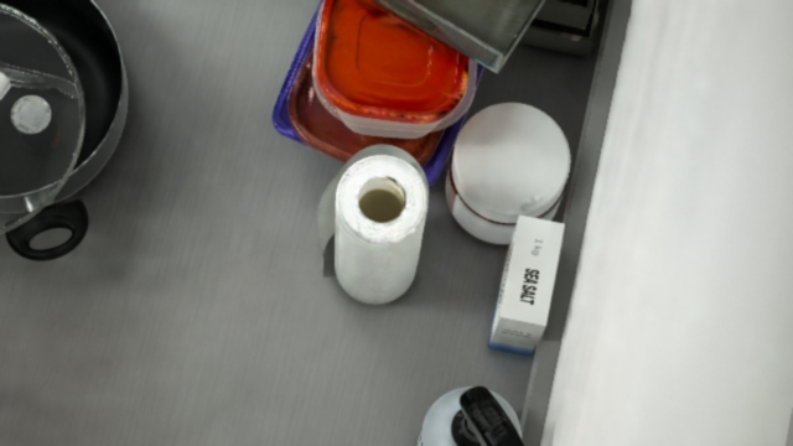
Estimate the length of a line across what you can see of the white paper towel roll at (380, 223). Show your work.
Actual span ≈ 10.3 cm
Edge pixels: (317, 213), (422, 231)
Apparent span = √((422 − 317)² + (231 − 213)²) = 107 px
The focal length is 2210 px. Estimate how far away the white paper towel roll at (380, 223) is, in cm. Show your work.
Distance from the camera = focal length × actual span ÷ apparent span = 2210 × 10.3 ÷ 107 = 212.7 cm
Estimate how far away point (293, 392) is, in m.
2.235
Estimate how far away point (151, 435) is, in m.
2.220
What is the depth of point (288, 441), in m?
2.223
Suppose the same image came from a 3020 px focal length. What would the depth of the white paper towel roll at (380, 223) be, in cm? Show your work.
Distance from the camera = focal length × actual span ÷ apparent span = 3020 × 10.3 ÷ 107 = 290.7 cm
